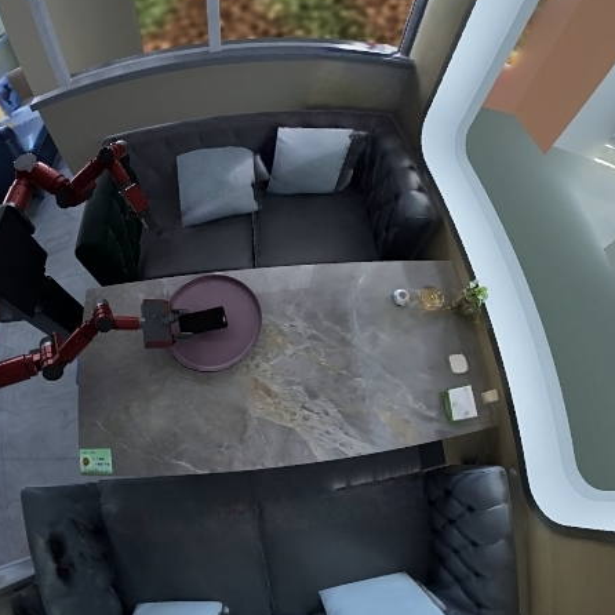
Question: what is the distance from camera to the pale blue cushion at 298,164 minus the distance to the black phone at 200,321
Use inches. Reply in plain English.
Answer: With the black phone at 200,321 set to zero depth, the pale blue cushion at 298,164 sits at 19.6 inches.

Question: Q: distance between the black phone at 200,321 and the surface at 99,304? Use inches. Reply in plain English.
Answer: The black phone at 200,321 and the surface at 99,304 sit about 13.3 inches from each other.

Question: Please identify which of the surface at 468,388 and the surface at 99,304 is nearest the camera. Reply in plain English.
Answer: Of the surface at 468,388 and the surface at 99,304, the shallower in depth is the surface at 99,304.

